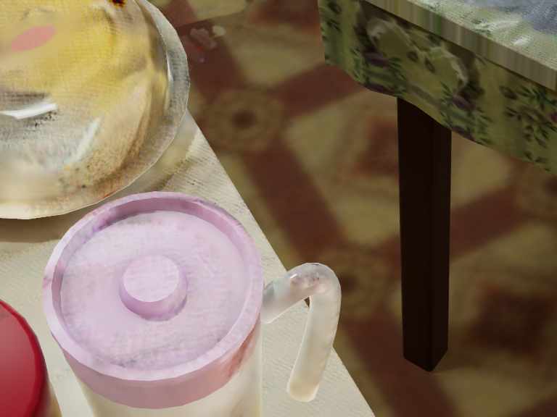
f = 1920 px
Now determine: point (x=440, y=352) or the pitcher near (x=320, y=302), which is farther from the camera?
Point (x=440, y=352)
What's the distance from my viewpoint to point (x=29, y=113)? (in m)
About 1.27 m
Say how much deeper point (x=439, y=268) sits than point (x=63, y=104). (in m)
About 0.71 m
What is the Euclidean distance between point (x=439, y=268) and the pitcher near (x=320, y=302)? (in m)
About 0.94 m
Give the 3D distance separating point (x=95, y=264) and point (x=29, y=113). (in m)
About 0.26 m
